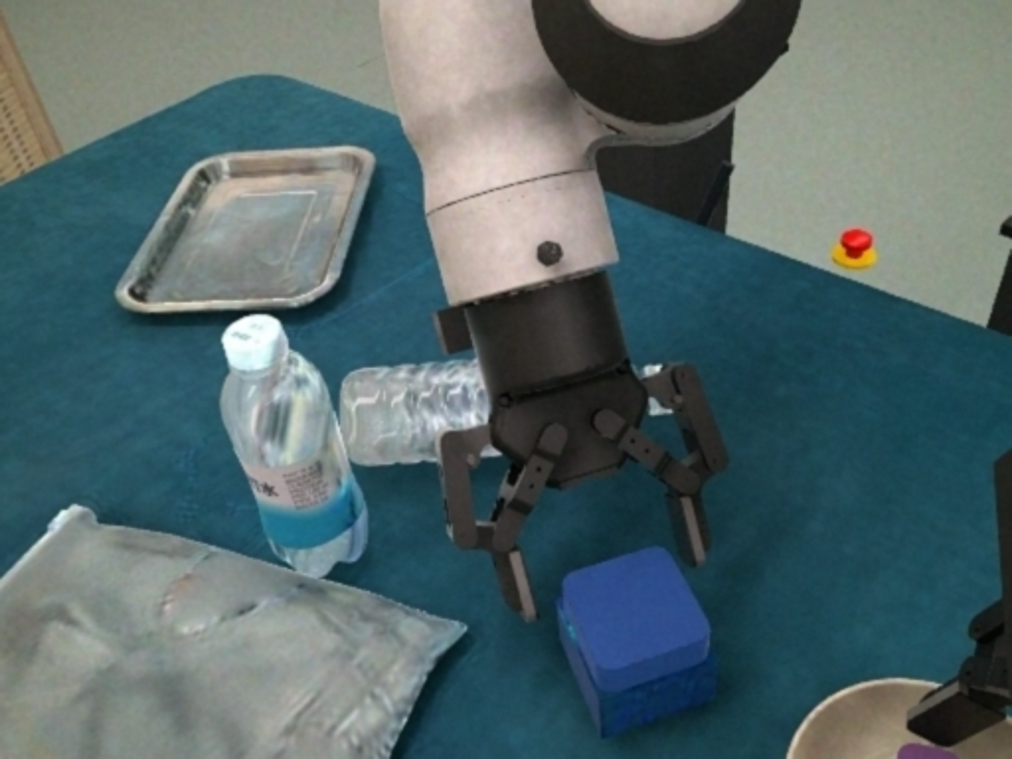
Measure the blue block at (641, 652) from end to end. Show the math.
Actual size ≈ 8.3 cm
Edges: (609, 559), (664, 717)
Size in pixels = √((664 - 609)² + (717 - 559)²) = 167 px
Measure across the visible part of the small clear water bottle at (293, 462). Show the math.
Actual size ≈ 5.3 cm
Edges: (249, 478), (343, 446)
Size in pixels = √((343 - 249)² + (478 - 446)²) = 99 px
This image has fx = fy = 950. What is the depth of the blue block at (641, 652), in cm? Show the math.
Distance = focal length × actual size / size in pixels = 950 × 8.3 / 167 = 47.2 cm
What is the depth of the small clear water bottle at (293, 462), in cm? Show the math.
Distance = focal length × actual size / size in pixels = 950 × 5.3 / 99 = 50.9 cm
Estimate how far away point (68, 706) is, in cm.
48.6
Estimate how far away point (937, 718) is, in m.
0.40
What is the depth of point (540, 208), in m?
0.43
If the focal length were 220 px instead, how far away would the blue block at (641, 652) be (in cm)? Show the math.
Distance = focal length × actual size / size in pixels = 220 × 8.3 / 167 = 10.9 cm
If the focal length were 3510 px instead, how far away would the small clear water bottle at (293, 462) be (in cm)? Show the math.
Distance = focal length × actual size / size in pixels = 3510 × 5.3 / 99 = 187.9 cm
